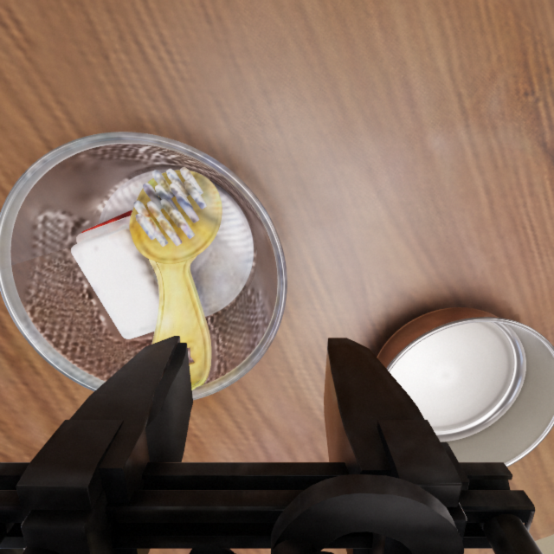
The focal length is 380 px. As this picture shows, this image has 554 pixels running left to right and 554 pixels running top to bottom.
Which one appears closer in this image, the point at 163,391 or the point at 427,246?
the point at 163,391

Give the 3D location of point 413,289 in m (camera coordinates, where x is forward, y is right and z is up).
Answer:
(0.212, 0.076, -0.007)

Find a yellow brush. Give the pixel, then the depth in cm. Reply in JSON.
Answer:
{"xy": [185, 214], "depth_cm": 17.9}

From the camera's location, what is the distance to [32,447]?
24.0cm

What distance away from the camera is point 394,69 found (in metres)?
0.18

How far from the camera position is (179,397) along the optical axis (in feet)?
0.31

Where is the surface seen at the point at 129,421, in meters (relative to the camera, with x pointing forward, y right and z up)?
(0.074, -0.029, -0.028)

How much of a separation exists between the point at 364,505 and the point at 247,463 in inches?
1.09

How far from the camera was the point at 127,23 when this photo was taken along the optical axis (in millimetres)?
169

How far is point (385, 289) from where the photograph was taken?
0.694ft

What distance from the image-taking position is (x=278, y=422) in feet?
0.78

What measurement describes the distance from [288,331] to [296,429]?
69mm

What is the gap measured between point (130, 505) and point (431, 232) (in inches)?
7.26

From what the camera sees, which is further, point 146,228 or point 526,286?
point 526,286

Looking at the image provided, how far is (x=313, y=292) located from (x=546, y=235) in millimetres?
128

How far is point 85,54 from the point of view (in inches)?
6.77

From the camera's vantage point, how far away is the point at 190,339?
7.15 inches

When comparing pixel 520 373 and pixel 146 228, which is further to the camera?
pixel 520 373
